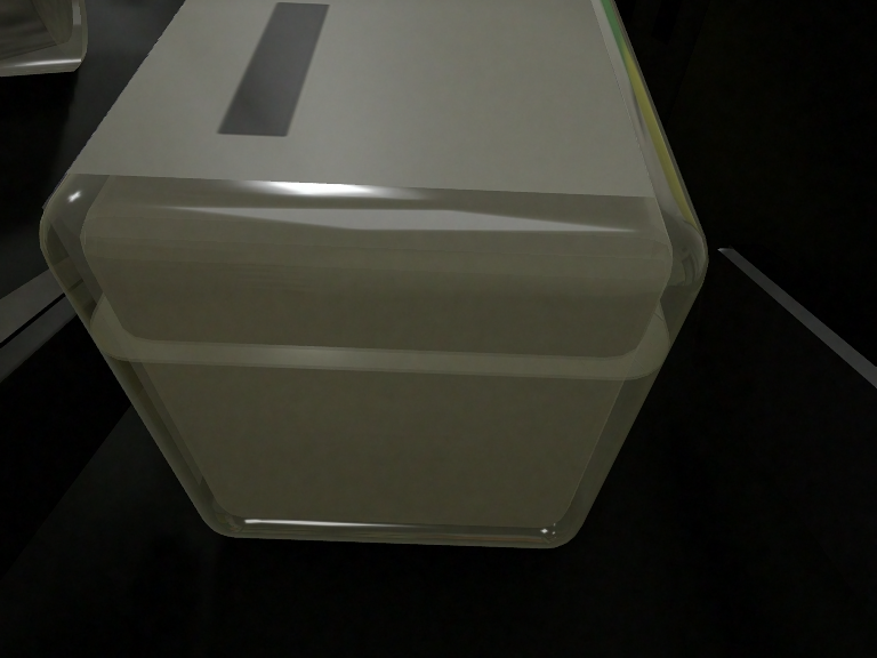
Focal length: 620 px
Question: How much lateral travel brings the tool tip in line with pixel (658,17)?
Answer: right 1.6 inches

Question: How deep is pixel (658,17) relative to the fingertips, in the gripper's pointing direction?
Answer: 2.1 inches

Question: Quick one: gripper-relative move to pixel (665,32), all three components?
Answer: right 1.7 inches, up 1.1 inches and forward 2.1 inches

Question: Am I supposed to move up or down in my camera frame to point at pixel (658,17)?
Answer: up

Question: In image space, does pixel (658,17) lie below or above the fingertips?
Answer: above

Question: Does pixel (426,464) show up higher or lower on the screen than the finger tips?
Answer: lower

